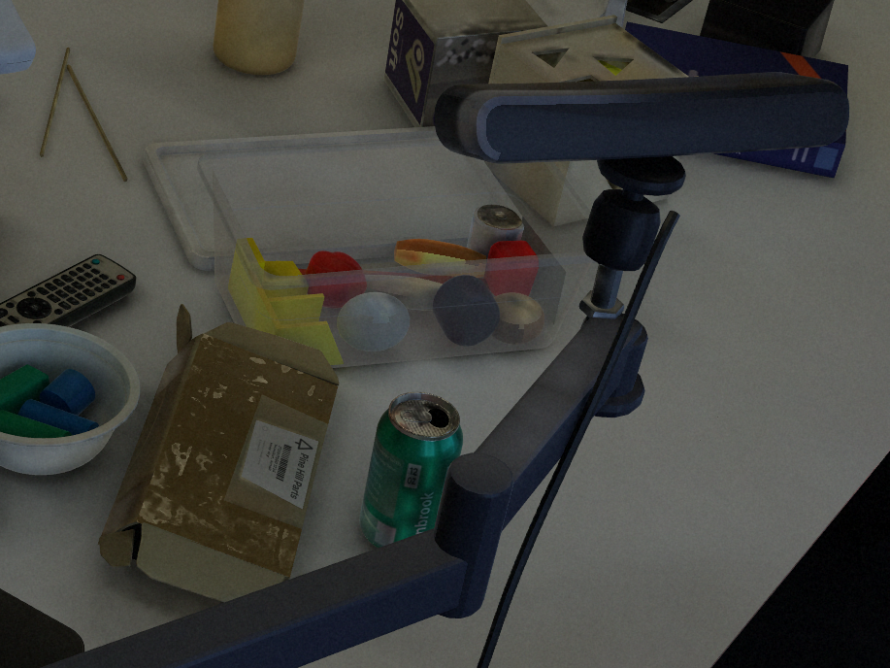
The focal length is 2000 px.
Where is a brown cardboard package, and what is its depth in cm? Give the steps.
Position in the image: (249, 424)
Opposite edges: (140, 433), (311, 490)
Size in the image = √((311 - 140)² + (490 - 433)²) = 180 px
Real size ≈ 14.5 cm
Distance = focal length × real size / size in the image = 2000 × 14.5 / 180 = 161.1 cm
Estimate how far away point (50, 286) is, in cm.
174.8
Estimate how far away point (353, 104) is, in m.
2.12
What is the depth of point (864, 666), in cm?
260.5
